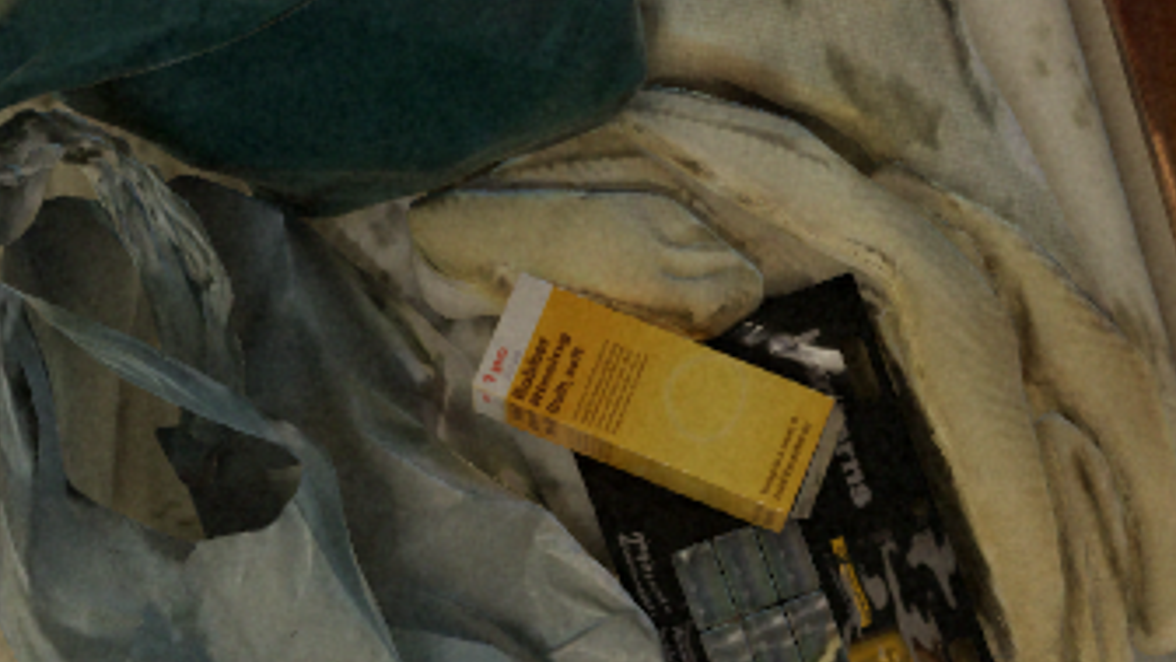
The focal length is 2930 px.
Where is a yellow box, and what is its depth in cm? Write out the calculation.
Location: (722, 429)
Edges: (494, 339), (825, 473)
Apparent size = √((825 − 494)² + (473 − 339)²) = 357 px
Real size ≈ 13.4 cm
Depth = focal length × real size ÷ apparent size = 2930 × 13.4 ÷ 357 = 110.0 cm
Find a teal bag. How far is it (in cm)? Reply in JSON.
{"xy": [323, 36], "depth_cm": 99.9}
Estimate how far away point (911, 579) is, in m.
1.133
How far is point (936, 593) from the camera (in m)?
1.133
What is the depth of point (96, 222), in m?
1.066
